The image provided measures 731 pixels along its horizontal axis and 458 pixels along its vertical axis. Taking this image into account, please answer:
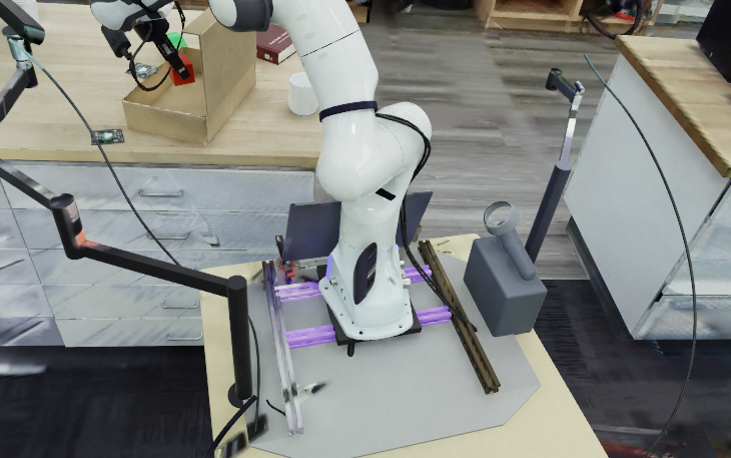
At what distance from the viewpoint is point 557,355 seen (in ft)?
7.290

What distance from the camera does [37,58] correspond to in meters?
1.730

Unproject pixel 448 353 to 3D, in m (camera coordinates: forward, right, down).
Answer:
(1.201, 0.163, 0.245)

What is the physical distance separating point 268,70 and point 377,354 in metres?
0.989

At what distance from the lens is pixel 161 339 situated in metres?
1.937

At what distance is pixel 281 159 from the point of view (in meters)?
1.505

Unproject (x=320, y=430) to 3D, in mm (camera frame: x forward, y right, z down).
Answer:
(1058, -77, 350)

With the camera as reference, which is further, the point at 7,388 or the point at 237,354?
the point at 7,388

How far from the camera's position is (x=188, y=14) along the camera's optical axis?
2.026m

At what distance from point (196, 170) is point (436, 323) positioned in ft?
2.316

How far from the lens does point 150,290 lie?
178.6 cm

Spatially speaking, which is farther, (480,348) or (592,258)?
(592,258)

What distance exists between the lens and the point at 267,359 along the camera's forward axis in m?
1.159

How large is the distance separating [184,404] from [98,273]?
0.518 meters

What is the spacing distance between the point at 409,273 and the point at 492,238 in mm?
193

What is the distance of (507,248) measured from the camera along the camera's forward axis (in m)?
1.223

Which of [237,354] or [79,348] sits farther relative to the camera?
[79,348]

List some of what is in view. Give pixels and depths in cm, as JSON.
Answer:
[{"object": "white drawer", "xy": [134, 333], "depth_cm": 190.6}]
